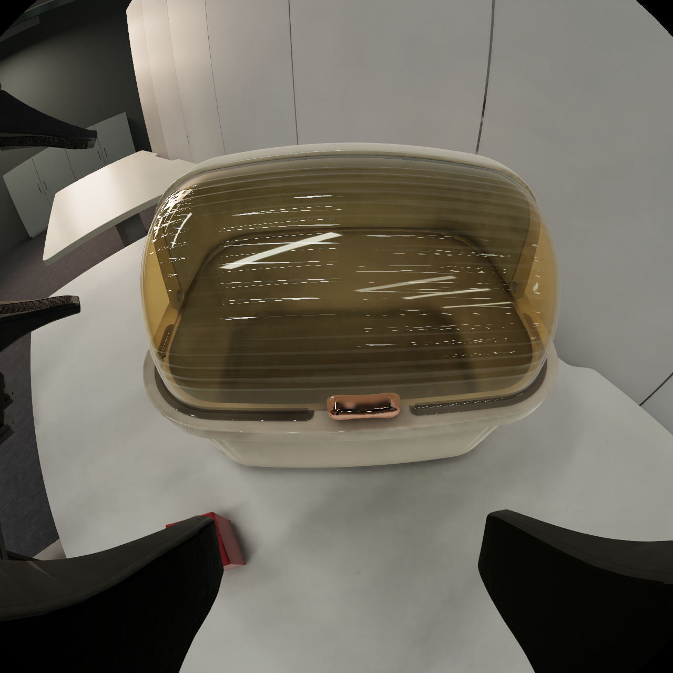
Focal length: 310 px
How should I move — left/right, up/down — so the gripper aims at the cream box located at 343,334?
0.1 centimeters to the left, then 6.4 centimeters up

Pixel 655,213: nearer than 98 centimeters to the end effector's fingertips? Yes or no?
yes

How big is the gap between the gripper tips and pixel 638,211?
42.8 centimeters

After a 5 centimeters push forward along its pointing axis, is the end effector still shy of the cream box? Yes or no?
yes

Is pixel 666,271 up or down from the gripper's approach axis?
up

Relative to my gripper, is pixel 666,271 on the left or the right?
right

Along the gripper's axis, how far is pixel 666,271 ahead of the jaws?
13.8 centimeters

